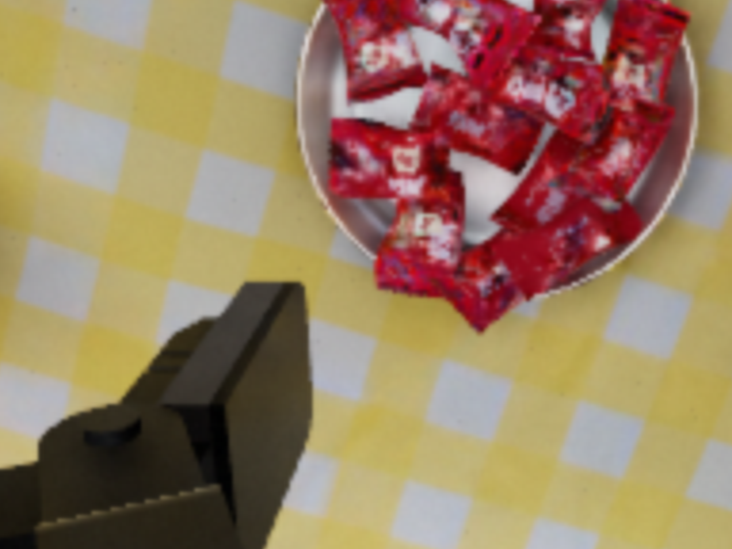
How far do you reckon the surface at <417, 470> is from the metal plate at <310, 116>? 15.0 cm
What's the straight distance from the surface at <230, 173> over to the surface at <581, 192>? 12.8 cm
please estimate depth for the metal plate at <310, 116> 37.0 cm
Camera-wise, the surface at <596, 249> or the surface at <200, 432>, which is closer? the surface at <200, 432>
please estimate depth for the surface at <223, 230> 40.2 cm
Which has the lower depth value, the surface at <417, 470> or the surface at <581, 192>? the surface at <581, 192>
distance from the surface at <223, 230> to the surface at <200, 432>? 30.2 cm
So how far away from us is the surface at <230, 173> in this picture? 39.5 cm
